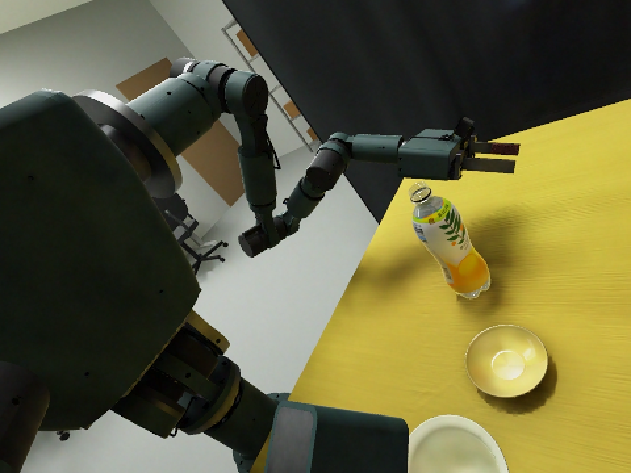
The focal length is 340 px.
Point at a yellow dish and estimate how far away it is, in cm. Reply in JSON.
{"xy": [512, 368], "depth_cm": 41.6}
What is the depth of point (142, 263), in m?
0.42
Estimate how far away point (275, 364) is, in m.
1.89
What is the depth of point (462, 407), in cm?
42.0
